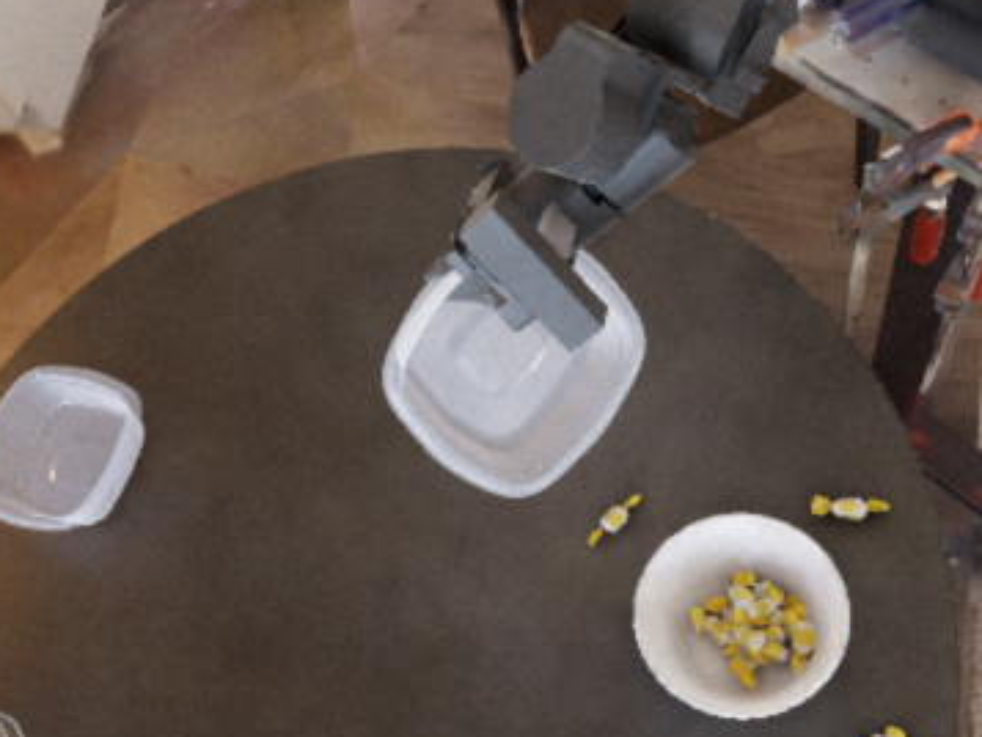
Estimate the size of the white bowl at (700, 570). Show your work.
True span ≈ 16.1 cm
Opposite edges: (633, 616), (849, 616)
Apparent span = 849 - 633 = 216 px
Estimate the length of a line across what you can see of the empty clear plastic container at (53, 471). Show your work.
True span ≈ 17.8 cm
Opposite edges: (19, 526), (96, 371)
Apparent span = √((96 - 19)² + (526 - 371)²) = 173 px
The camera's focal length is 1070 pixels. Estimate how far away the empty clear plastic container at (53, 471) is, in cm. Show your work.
Distance = focal length × true span / apparent span = 1070 × 17.8 / 173 = 110.1 cm
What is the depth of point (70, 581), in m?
1.087
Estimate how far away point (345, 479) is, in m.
1.046
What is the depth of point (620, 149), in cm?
55.3
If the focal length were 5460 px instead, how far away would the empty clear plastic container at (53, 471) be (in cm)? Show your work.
Distance = focal length × true span / apparent span = 5460 × 17.8 / 173 = 561.8 cm
